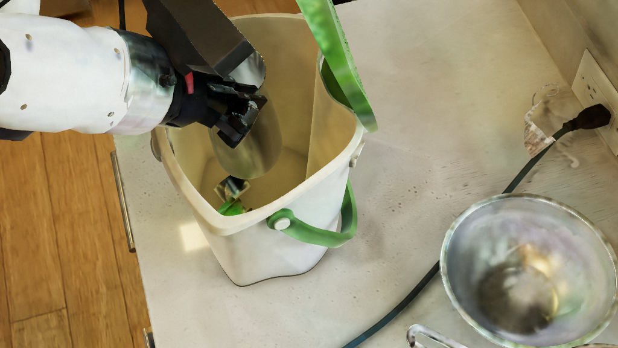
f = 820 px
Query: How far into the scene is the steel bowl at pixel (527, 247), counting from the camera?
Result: roughly 991 mm
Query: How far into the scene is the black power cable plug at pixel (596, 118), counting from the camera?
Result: roughly 1040 mm
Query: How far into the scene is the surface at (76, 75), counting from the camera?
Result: roughly 598 mm
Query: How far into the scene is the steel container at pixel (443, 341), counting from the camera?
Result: roughly 822 mm
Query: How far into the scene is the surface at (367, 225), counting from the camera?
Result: roughly 1029 mm
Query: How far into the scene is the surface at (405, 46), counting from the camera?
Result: roughly 1198 mm
